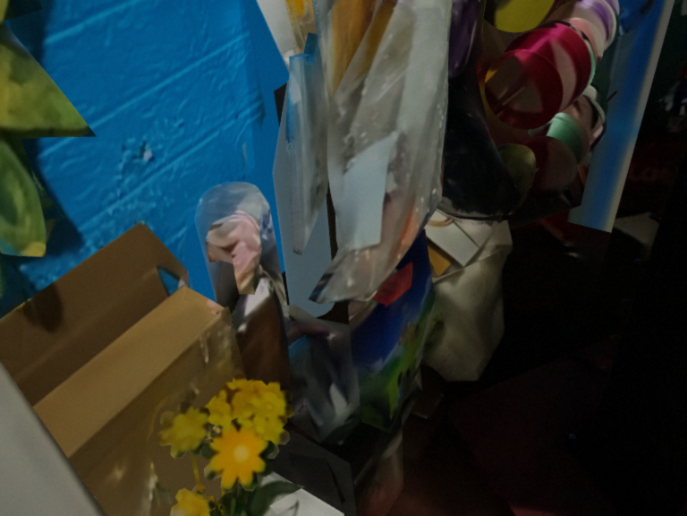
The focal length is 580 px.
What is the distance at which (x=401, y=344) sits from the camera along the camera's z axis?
68.3cm

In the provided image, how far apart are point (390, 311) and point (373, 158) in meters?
0.163

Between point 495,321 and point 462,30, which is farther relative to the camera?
point 495,321

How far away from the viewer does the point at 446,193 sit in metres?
0.713

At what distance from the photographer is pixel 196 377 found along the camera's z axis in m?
0.561

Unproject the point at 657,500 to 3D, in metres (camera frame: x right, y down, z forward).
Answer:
(0.417, 0.322, 0.774)

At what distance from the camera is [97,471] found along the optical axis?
0.482 m

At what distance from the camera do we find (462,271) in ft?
2.669

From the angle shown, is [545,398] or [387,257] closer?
[387,257]

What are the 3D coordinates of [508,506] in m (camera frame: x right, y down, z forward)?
(0.240, 0.361, 0.847)

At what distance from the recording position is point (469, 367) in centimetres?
77.8

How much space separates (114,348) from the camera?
0.535 meters

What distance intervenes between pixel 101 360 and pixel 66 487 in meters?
0.281

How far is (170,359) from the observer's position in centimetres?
52.7

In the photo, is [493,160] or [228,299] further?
[493,160]

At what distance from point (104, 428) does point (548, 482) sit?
2.185ft

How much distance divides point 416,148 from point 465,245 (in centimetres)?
21.7

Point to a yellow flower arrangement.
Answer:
(258, 421)
